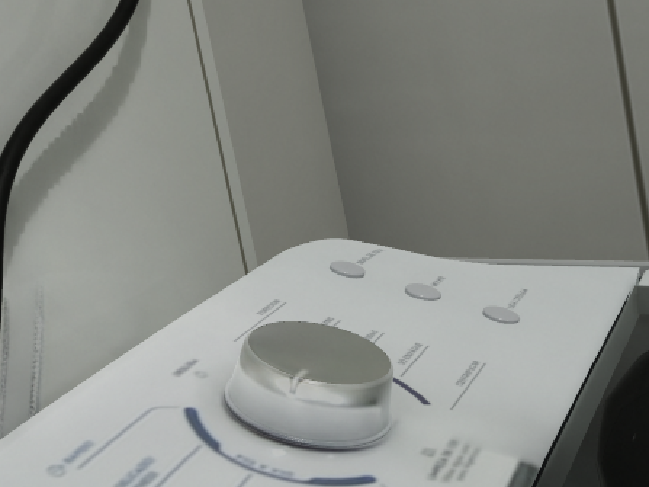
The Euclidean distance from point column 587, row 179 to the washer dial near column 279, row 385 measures 0.47 m.
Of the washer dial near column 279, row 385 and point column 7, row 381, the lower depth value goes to the washer dial near column 279, row 385.
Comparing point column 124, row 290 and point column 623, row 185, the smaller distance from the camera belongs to point column 124, row 290.
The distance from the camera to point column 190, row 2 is 0.75 m.
